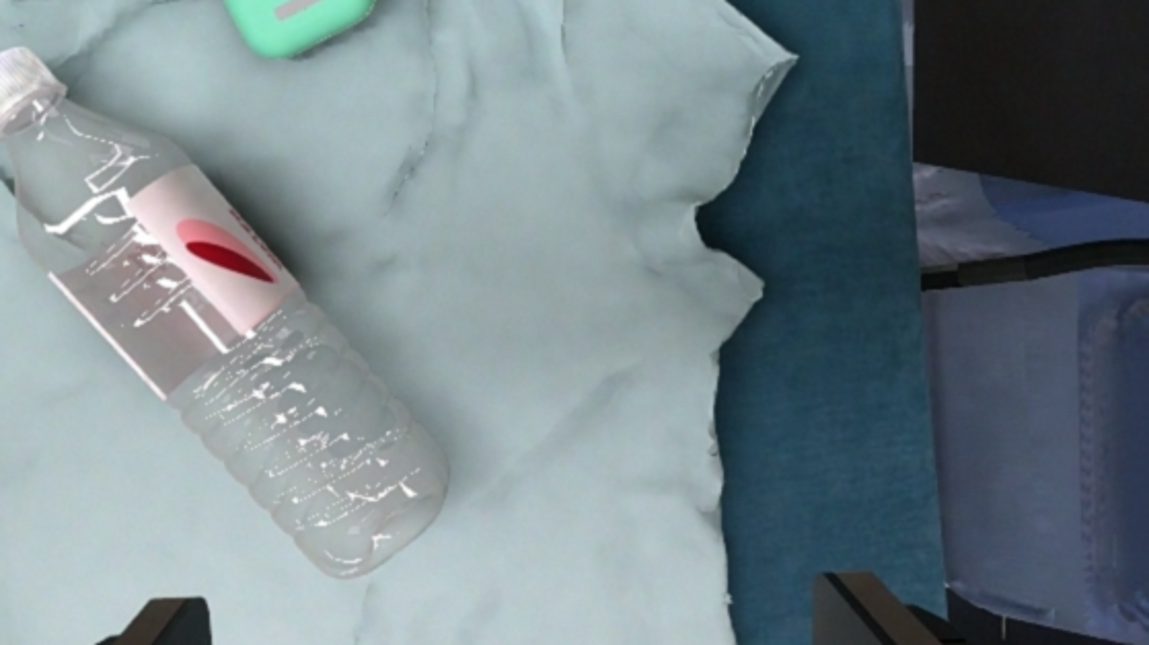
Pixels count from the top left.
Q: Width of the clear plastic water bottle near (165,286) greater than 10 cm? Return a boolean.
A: False
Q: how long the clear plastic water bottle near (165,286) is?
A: close to 21.0 cm
